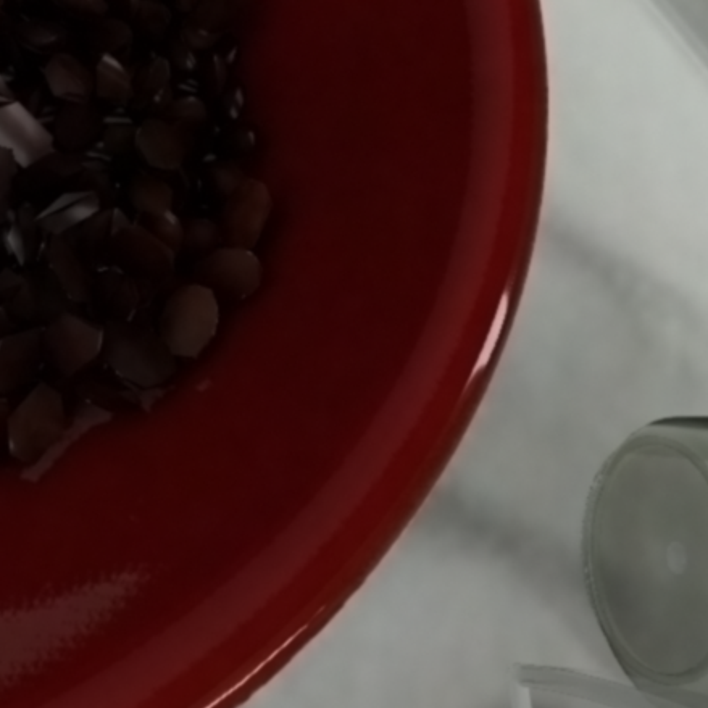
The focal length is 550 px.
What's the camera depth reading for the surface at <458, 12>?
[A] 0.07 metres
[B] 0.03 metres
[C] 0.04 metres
[A]
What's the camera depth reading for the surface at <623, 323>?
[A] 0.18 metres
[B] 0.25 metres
[A]
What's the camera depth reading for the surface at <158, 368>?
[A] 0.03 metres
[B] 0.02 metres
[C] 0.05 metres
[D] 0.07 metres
[D]
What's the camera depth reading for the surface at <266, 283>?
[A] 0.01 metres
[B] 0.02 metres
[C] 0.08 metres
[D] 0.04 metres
[C]
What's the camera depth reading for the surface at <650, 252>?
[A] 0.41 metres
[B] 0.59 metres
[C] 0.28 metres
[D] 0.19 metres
[D]
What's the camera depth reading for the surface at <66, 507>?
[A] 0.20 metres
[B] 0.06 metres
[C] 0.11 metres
[B]
